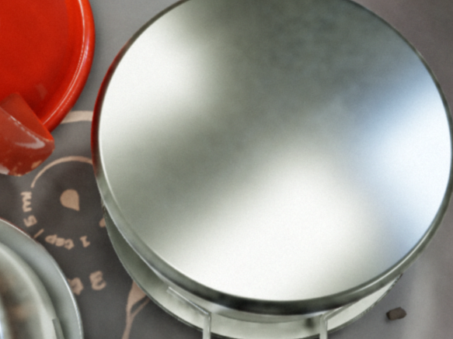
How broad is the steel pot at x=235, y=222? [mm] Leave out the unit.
80
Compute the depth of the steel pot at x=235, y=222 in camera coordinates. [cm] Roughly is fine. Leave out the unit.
10
